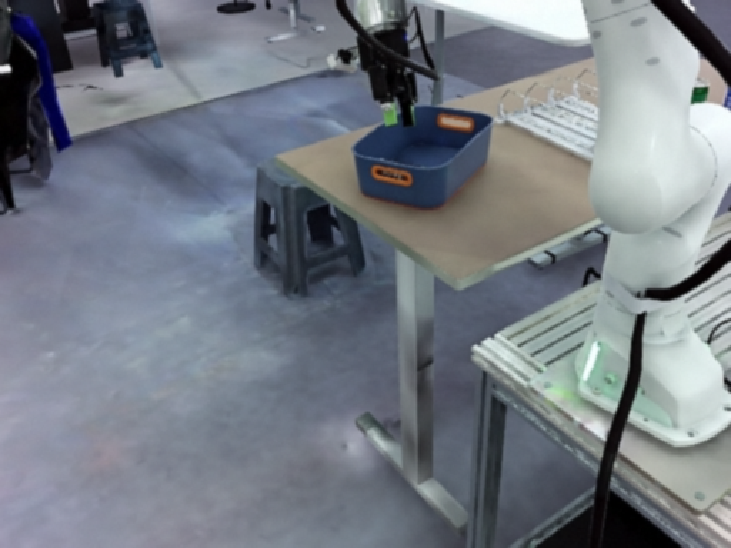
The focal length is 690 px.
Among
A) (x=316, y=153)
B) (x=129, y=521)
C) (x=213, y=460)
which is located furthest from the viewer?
(x=213, y=460)

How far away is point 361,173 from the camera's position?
126.3cm

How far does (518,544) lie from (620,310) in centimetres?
82.2

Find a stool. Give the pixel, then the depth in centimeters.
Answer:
[294, 207], 240.2 centimeters

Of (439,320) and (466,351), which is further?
(439,320)

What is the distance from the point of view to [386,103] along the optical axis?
4.006ft

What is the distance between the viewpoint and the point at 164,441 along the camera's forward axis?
2.011 meters

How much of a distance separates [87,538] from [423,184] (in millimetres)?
1279

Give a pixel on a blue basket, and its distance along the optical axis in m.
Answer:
(420, 141), 1.468 m

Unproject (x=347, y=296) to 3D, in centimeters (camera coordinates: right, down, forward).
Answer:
(-6.7, 8.3, 256.8)

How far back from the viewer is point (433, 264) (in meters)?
1.094

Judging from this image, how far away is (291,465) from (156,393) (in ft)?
1.821

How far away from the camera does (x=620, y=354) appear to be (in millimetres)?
937

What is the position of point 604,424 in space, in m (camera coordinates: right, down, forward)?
(0.334, 0.211, 0.963)

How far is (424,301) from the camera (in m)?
1.446

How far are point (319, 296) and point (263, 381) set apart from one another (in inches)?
18.98

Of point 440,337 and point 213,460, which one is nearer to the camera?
point 213,460

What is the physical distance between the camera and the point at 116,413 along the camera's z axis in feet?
6.949

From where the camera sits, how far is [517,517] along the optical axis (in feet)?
5.706
